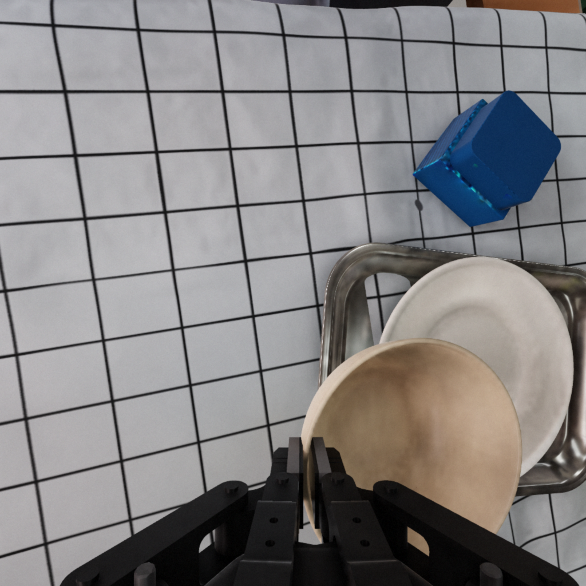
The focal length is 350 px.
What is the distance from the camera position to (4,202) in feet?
0.673

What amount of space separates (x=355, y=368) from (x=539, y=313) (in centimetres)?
21.5

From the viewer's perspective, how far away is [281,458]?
0.157 m

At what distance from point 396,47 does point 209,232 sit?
20.4cm

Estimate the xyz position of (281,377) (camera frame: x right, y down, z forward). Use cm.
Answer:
(-0.8, 6.0, 24.6)

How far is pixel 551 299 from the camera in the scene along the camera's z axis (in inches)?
11.12

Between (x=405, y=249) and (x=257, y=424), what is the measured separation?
0.164 m

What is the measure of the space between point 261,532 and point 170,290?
0.546 feet

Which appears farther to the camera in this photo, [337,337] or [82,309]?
[337,337]

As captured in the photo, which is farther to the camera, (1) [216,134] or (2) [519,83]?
(2) [519,83]

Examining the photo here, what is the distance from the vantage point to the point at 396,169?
269 millimetres

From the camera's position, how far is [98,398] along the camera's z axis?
0.218 meters

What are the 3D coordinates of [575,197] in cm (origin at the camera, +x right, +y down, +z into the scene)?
(25.7, -8.7, 31.5)

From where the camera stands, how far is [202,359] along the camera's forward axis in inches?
9.18

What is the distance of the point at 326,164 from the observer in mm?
256

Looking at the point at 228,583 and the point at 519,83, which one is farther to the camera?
the point at 519,83

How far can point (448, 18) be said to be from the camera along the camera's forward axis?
27.8 centimetres
